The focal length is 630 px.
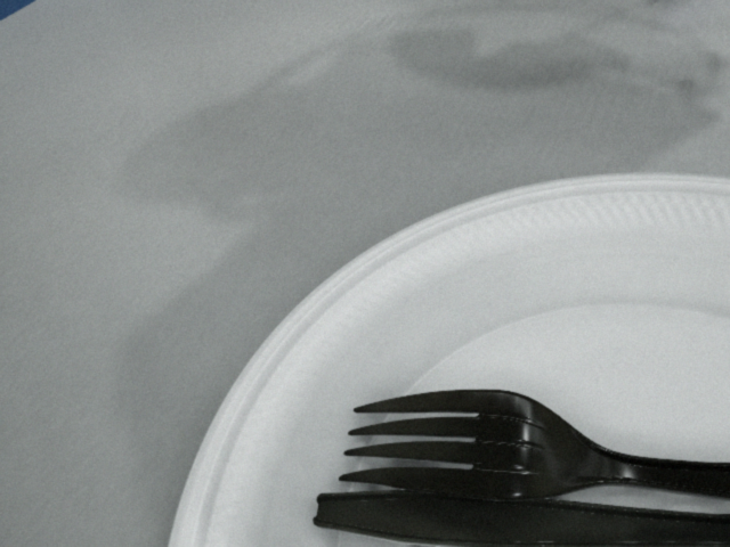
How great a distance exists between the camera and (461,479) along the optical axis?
148 mm

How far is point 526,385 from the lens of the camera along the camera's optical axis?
0.611 feet

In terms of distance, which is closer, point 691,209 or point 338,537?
point 338,537

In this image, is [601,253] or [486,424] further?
[601,253]

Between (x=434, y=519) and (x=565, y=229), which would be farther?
(x=565, y=229)

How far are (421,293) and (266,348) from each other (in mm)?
52

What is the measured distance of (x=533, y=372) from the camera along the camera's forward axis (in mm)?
189

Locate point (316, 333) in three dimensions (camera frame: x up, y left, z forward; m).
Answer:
(-0.018, 0.014, 0.186)

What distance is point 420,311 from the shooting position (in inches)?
7.80

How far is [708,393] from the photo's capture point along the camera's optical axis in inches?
6.79

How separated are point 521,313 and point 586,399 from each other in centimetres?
3.6

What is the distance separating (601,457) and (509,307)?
0.064 metres

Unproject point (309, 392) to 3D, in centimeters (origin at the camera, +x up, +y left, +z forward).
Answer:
(-3.4, 1.6, 17.8)

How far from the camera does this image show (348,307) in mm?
192

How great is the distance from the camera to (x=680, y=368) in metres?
0.180

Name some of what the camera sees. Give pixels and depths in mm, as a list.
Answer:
- black plastic fork [522,457]: 146 mm

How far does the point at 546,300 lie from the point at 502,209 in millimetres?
33

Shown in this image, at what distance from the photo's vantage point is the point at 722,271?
0.620 feet
